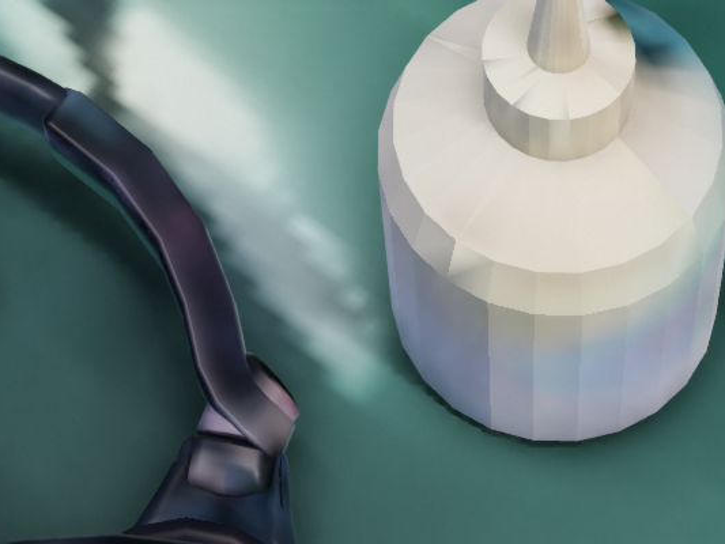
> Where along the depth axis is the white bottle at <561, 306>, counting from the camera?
The depth of the white bottle at <561, 306> is 47.2 cm.
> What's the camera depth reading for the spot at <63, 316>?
The spot at <63, 316> appears at a camera distance of 54.5 cm.
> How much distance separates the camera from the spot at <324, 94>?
The camera depth at the spot at <324, 94> is 56.2 cm.
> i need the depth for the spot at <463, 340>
The camera sees the spot at <463, 340> at a depth of 49.7 cm.
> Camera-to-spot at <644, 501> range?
The camera's distance to the spot at <644, 501> comes out to 52.3 cm.
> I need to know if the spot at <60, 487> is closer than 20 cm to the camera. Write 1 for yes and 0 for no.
0
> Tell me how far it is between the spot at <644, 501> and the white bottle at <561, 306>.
The distance from the spot at <644, 501> to the white bottle at <561, 306> is 6.5 cm.
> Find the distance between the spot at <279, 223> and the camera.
The spot at <279, 223> lies at roughly 55.1 cm from the camera.
